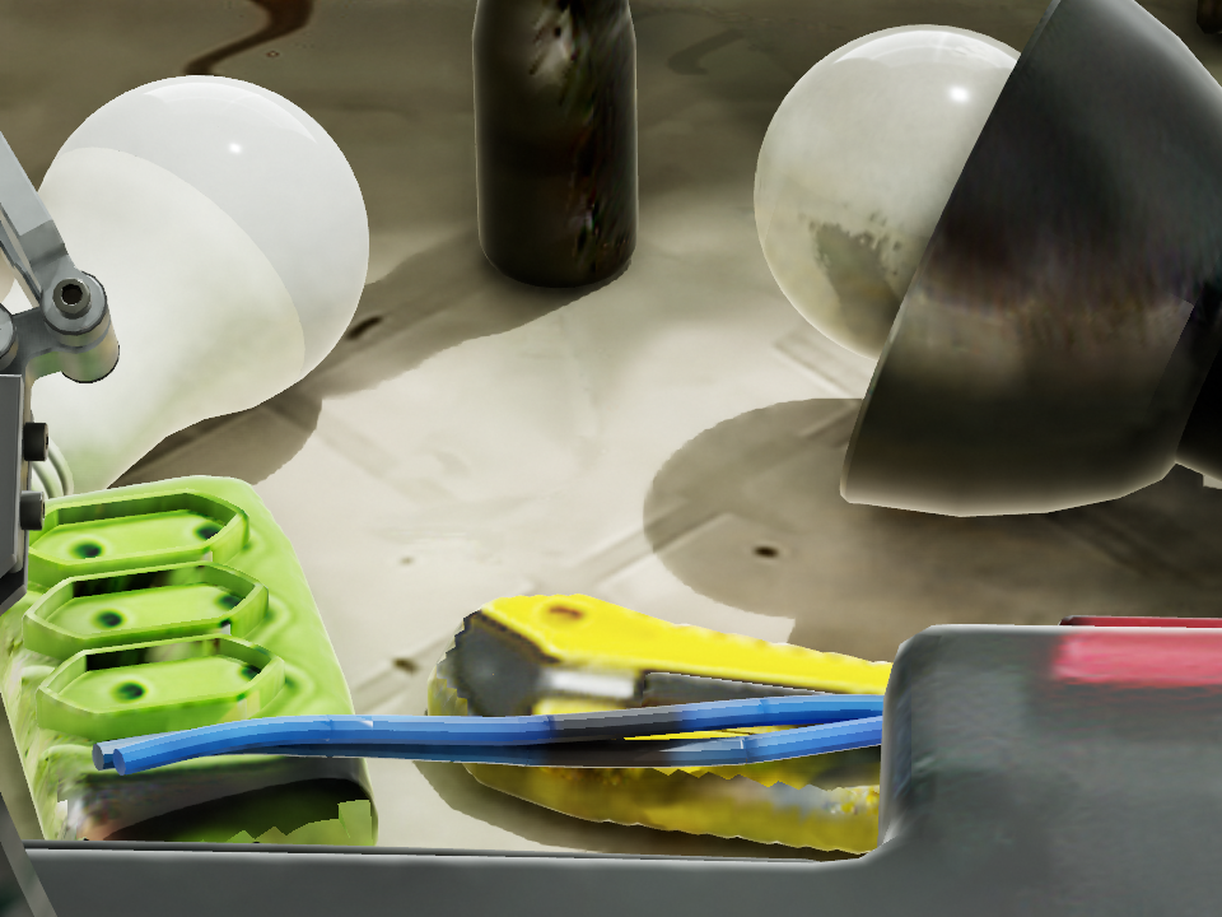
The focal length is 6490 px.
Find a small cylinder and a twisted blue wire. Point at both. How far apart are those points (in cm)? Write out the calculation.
Small cylinder: at (578, 195), depth ≈ 115.2 cm
Twisted blue wire: at (593, 727), depth ≈ 102.1 cm
Gap in the image plane ≈ 8.9 cm
Depth gap = 115.2 - 102.1 = 13.1 cm
Distance = √(gap in the image plane² + depth gap²) = √(8.9² + 13.1²) = 15.8 cm
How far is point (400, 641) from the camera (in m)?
1.081
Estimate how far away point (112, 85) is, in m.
1.214
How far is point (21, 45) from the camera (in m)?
1.225
